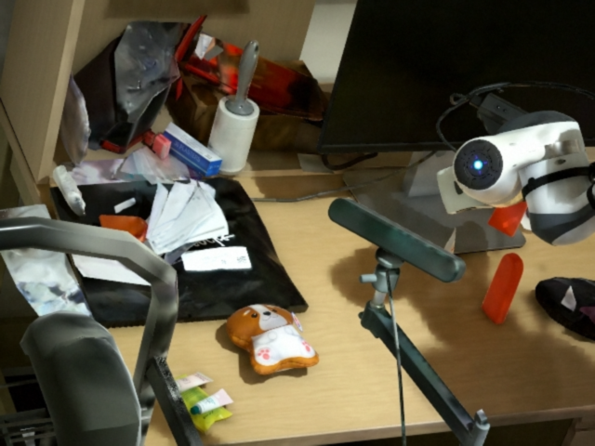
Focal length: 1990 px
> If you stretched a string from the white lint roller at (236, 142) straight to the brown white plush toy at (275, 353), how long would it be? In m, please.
0.4 m
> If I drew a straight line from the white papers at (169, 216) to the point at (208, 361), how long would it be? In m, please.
0.2 m
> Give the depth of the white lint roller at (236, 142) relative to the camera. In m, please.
3.1 m
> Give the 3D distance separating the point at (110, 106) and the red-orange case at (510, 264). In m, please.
0.7 m
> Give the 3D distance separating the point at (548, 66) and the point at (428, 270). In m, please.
0.8 m
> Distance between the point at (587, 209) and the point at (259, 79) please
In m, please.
0.8 m
